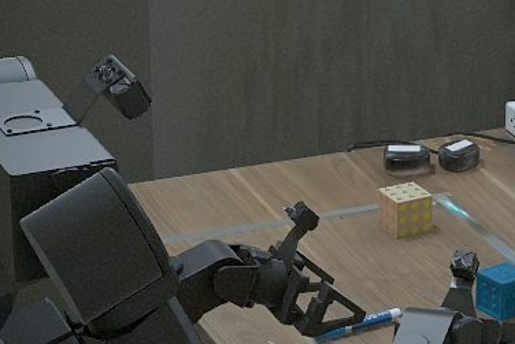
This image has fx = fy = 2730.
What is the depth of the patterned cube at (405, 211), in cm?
397.1
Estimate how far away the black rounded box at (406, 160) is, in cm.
395.0
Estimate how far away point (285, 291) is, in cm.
326.1
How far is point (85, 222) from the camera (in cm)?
262.8
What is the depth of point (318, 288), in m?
3.37
